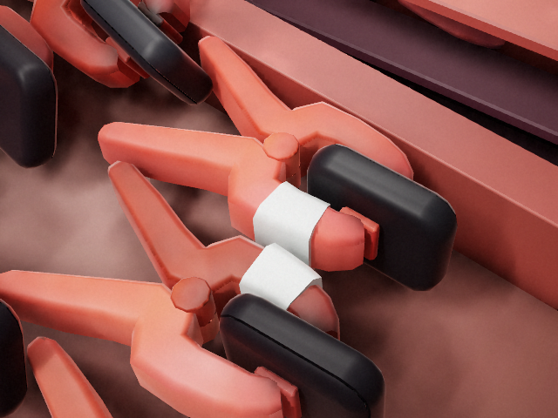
### Does the spot at pixel (x=539, y=115) lie beyond 7 in of the camera? True or false?
True

### Compute the depth of the spot at pixel (x=237, y=321) in camera coordinates.
7.3 in

### how about the spot at pixel (x=238, y=179), is it farther than 3.8 in from the camera
True or false?
True

### I'd like the distance from the camera to the spot at pixel (x=143, y=43).
9.0 in

### Say the depth of the spot at pixel (x=115, y=125).
9.1 in

